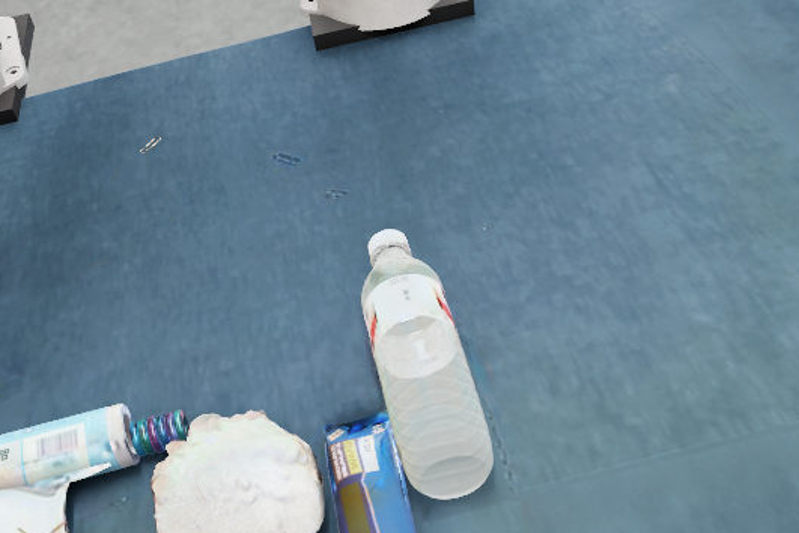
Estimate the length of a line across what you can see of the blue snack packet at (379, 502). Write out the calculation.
Actual span ≈ 5.0 cm
Edge pixels: (335, 512), (408, 496)
Span in pixels = √((408 - 335)² + (512 - 496)²) = 75 px
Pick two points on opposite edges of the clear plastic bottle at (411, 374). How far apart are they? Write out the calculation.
Actual span ≈ 6.1 cm
Edge pixels: (380, 382), (466, 361)
Span in pixels = √((466 - 380)² + (382 - 361)²) = 89 px
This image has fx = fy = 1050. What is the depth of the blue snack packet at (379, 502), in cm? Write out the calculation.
Distance = focal length · actual span / span in pixels = 1050 · 5.0 / 75 = 70.0 cm
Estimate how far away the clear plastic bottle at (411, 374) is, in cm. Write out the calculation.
Distance = focal length · actual span / span in pixels = 1050 · 6.1 / 89 = 72.0 cm
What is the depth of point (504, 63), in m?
1.039
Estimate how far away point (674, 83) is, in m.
0.969
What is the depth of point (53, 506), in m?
0.749
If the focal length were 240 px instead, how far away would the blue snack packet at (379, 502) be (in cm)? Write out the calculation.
Distance = focal length · actual span / span in pixels = 240 · 5.0 / 75 = 16.0 cm
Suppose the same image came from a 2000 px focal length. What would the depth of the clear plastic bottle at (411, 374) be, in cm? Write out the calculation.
Distance = focal length · actual span / span in pixels = 2000 · 6.1 / 89 = 137.1 cm
